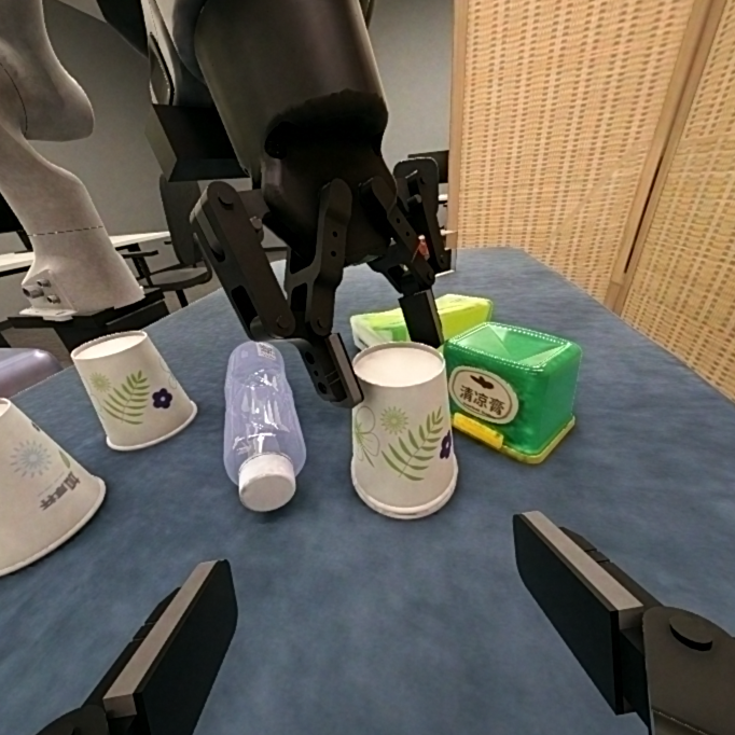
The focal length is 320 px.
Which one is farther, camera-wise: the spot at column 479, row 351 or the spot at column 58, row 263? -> The spot at column 58, row 263.
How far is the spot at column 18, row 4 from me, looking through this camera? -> 16.7 inches.
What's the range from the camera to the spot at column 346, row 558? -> 6.9 inches.
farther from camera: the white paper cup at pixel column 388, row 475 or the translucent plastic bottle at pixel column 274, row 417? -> The translucent plastic bottle.
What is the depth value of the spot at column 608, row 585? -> 2.5 inches.
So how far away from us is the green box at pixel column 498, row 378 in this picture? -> 8.5 inches.
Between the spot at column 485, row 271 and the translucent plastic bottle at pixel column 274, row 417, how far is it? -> 24.1 inches.
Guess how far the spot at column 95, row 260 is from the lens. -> 23.4 inches.
